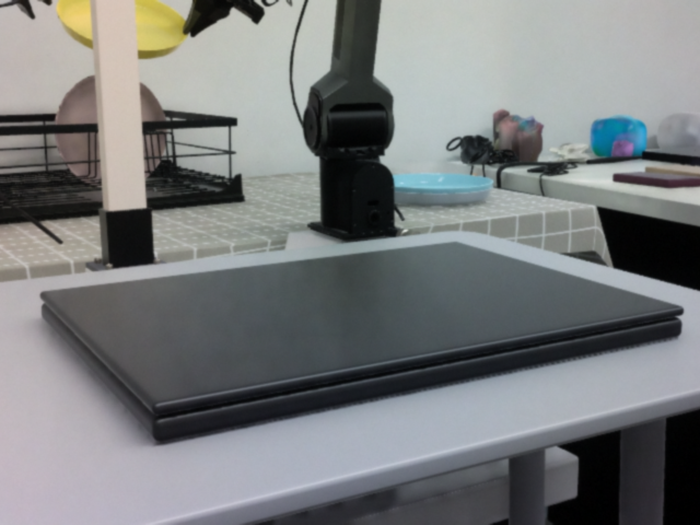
Compute the depth of the blue plate seen at <451, 183> in camera coordinates. I need it in cm. Leave out the unit. 157
From this vantage point, how far off is the spot at <538, 7> in cm? Leave out the unit. 207
the depth at the black dish rack seen at <45, 128> in cm? Leave out the unit. 130
I'm trying to figure out if the laptop computer seen at <324, 312> or the black flat slab seen at <698, 158> is closer to the camera. Which? laptop computer
From this vantage point, how far off is the spot at <276, 340> in cm? Leave out the unit. 50
Range to the spot at <580, 405> in cm? Leave out the unit. 46
From where this photo was taken, how far away is the spot at <677, 459> in cm? Leave out the unit. 167
From where the camera sits, does the spot at <182, 401> lie nearer than the spot at <552, 159>? Return a boolean. true
